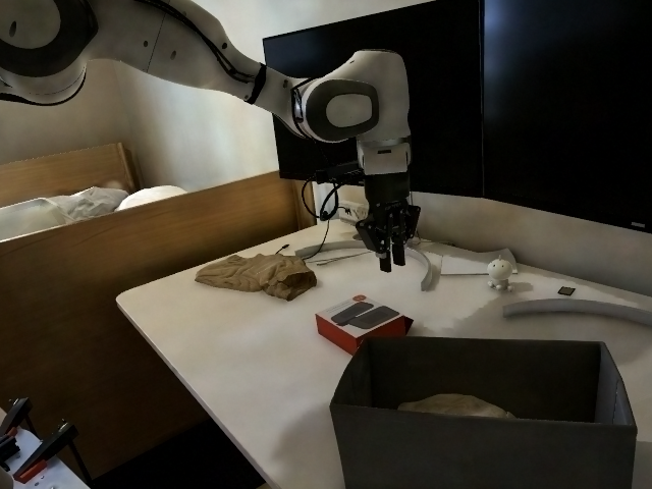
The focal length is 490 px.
[INFO] additional distance the spot at pixel (221, 483) beyond the spot at pixel (259, 416): 0.941 m.
[INFO] real distance the spot at pixel (330, 284) to the spot at pixel (221, 483): 0.963 m.
[INFO] distance the spot at pixel (252, 142) to the spot at pixel (259, 416): 1.435 m.
[INFO] measured depth of the spot at pixel (600, 420): 0.562 m.
[INFO] z offset the spot at pixel (330, 284) from the spot at pixel (387, 176): 0.350 m.
[INFO] depth reading for the spot at pixel (252, 142): 1.982 m.
[INFO] the spot at pixel (324, 146) to the spot at pixel (600, 420) straight line: 0.850 m.
[INFO] depth to the spot at pixel (324, 146): 1.217 m.
